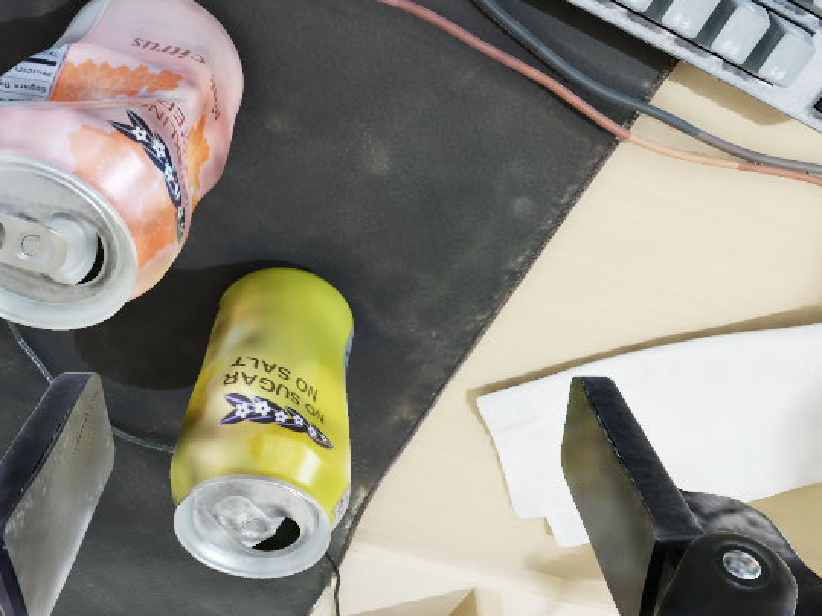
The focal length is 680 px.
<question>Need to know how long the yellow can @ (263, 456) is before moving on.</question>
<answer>0.122 m</answer>
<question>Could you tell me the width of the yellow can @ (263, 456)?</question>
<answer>0.062 m</answer>
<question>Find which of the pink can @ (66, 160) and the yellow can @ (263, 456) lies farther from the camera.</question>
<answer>the yellow can</answer>
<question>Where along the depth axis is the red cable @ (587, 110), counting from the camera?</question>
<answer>0.257 m</answer>
